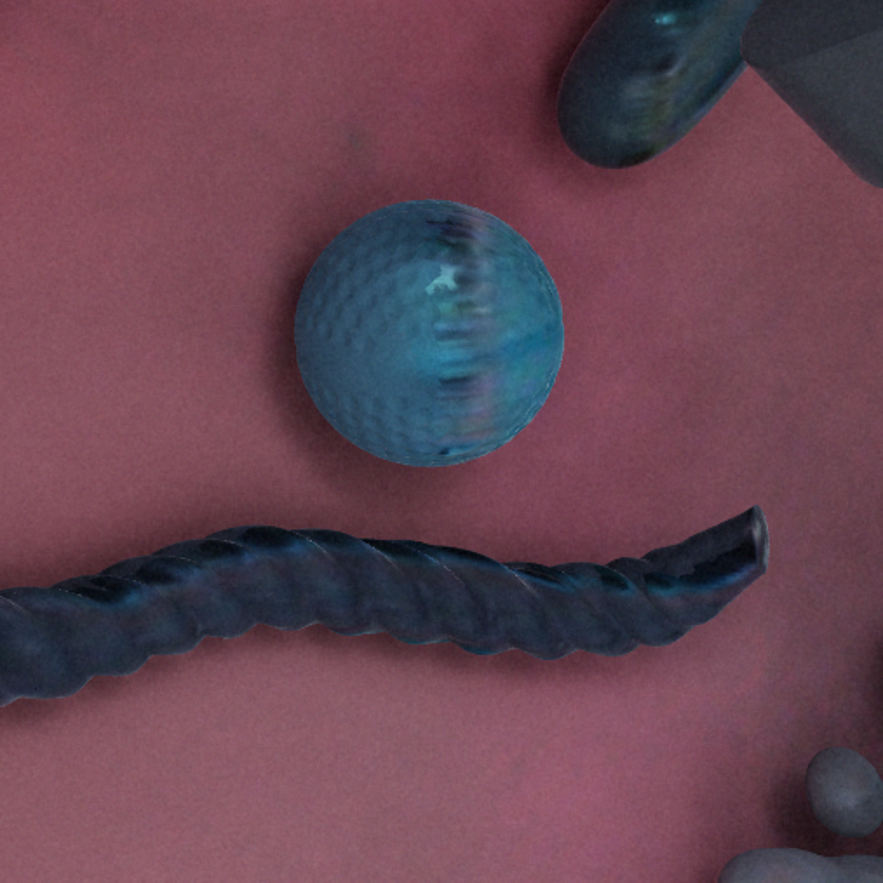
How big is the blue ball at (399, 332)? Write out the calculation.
True size: about 4.1 cm
Edge pixels: (294, 332), (563, 332)
Size in the image = 563 - 294 = 269 px
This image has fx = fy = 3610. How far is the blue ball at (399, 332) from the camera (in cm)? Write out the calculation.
Distance from the camera = focal length * true size / size in the image = 3610 * 4.1 / 269 = 55.0 cm
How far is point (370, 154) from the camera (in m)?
0.58
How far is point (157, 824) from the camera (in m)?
0.54
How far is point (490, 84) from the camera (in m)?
0.60
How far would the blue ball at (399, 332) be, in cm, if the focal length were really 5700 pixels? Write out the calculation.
Distance from the camera = focal length * true size / size in the image = 5700 * 4.1 / 269 = 86.9 cm
